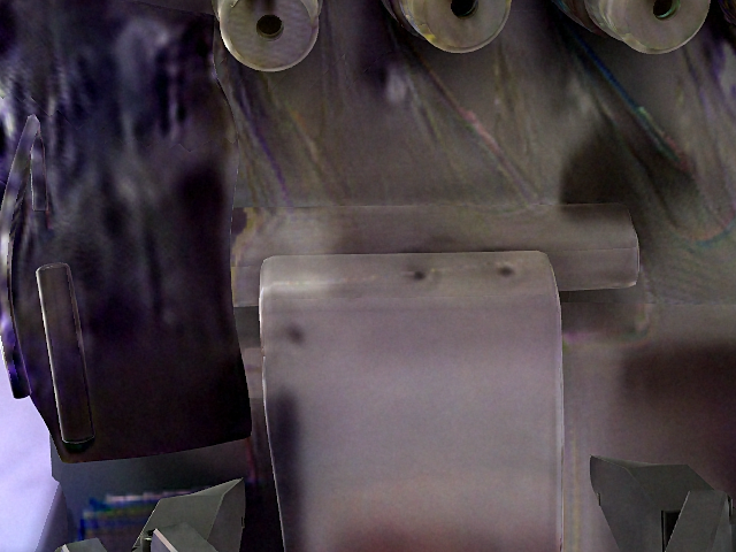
### Estimate depth: the spot at pixel x=280, y=352.
Options: 22.4 cm | 11.2 cm | 5.6 cm
22.4 cm

### camera to the spot at pixel x=335, y=151 distance pls
Options: 7.2 cm | 13.0 cm | 23.5 cm
23.5 cm

### What depth does the camera see the spot at pixel x=477, y=536 at?
Options: 11.0 cm | 23.6 cm
23.6 cm

### What's the depth to the spot at pixel x=681, y=314?
Options: 102.0 cm | 12.8 cm | 51.0 cm | 25.6 cm
25.6 cm

### Find the distance between the spot at pixel x=672, y=193 and the camera.
Options: 42.0 cm | 23.9 cm
23.9 cm

### the depth at the spot at pixel x=96, y=481?
Options: 51.3 cm | 25.5 cm
25.5 cm

### dist the spot at pixel x=477, y=536 to the spot at pixel x=96, y=481?
Options: 4.8 cm | 9.6 cm
9.6 cm

